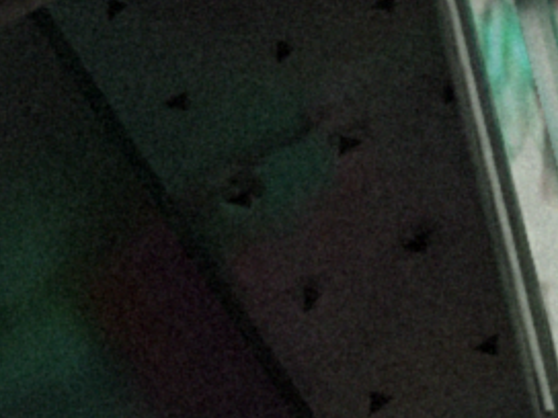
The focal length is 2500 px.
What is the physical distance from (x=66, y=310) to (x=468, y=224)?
8.2 cm

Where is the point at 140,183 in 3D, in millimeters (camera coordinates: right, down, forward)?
(-28, -5, 511)

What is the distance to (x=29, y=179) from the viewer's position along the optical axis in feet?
1.667

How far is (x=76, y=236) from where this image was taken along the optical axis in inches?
19.81

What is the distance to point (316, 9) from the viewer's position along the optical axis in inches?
20.54

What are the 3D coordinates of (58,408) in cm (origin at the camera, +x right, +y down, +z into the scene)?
(-4.3, 3.9, 48.4)

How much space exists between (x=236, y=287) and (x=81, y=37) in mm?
64

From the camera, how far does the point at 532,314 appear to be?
47.3 centimetres

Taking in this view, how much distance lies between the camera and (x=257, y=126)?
19.94 inches

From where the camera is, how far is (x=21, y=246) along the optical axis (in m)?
0.501

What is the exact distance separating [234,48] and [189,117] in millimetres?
20

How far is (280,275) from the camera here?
0.491 meters

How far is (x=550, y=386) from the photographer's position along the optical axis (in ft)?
1.527

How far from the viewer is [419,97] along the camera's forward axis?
0.514 metres

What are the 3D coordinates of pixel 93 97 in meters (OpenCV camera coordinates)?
(-0.038, -0.023, 0.513)
